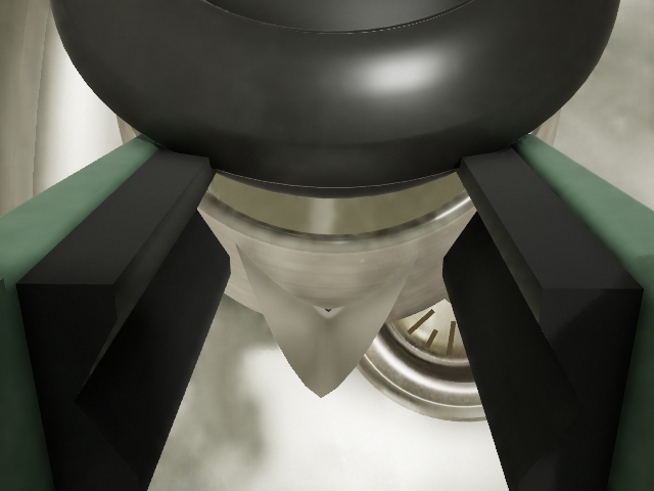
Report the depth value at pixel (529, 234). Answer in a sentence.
The estimated depth of pixel (529, 234) from the camera is 62 mm.
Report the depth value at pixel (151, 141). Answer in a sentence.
The estimated depth of pixel (151, 141) from the camera is 93 mm.
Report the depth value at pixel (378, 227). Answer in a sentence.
The estimated depth of pixel (378, 227) from the camera is 276 mm.
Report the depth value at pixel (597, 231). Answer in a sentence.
The estimated depth of pixel (597, 231) from the camera is 62 mm.
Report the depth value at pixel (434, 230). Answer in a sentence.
The estimated depth of pixel (434, 230) from the camera is 135 mm.
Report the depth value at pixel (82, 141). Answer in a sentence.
The estimated depth of pixel (82, 141) from the camera is 313 mm.
